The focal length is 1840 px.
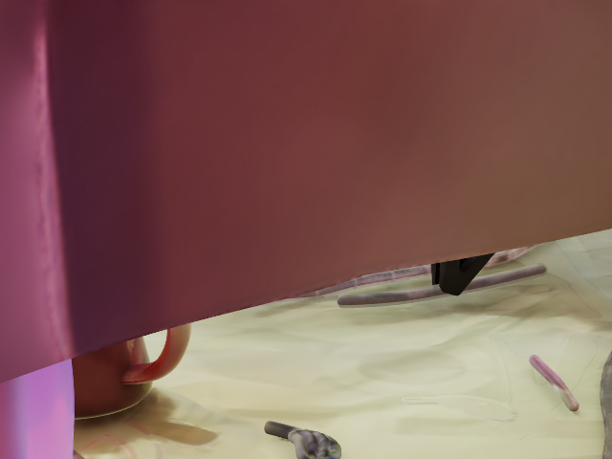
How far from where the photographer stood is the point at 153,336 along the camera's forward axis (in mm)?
1016

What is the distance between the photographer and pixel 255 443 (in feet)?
2.839

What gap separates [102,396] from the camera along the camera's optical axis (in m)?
0.881

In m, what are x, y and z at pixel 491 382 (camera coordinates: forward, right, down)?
(0.955, 0.097, 0.079)

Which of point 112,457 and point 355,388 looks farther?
point 355,388

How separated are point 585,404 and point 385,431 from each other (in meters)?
0.111

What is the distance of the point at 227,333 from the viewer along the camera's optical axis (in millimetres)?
1024

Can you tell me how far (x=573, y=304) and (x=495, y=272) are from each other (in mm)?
77

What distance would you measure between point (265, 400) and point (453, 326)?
0.537ft

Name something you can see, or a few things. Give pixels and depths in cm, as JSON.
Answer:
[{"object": "small dark plant bud", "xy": [311, 448], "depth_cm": 83.6}]

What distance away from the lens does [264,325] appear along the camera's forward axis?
1039 millimetres

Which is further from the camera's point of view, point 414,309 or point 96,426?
point 414,309

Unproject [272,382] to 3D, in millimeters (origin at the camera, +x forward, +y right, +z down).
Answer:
(948, -18, 79)

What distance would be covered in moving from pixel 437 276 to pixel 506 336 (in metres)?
0.067

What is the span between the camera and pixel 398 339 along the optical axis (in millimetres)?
1019

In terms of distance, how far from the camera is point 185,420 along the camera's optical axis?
892 mm

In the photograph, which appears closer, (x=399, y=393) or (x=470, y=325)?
(x=399, y=393)

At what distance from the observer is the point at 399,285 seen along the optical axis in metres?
1.121
